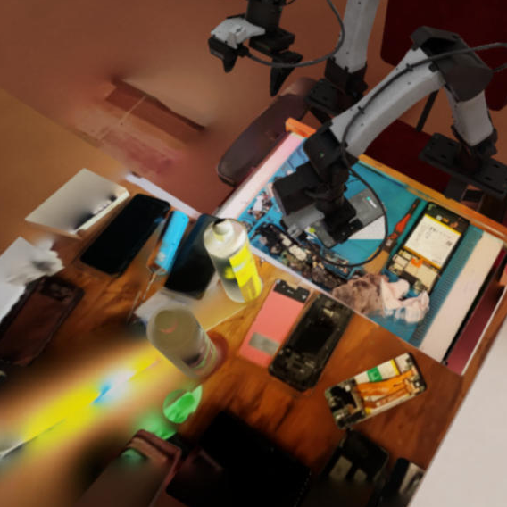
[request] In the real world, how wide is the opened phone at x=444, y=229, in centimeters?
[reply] 9.7 centimetres.
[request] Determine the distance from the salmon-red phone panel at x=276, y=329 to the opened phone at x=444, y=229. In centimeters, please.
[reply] 43.7 centimetres.
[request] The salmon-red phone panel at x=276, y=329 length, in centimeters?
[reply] 16.1 centimetres.
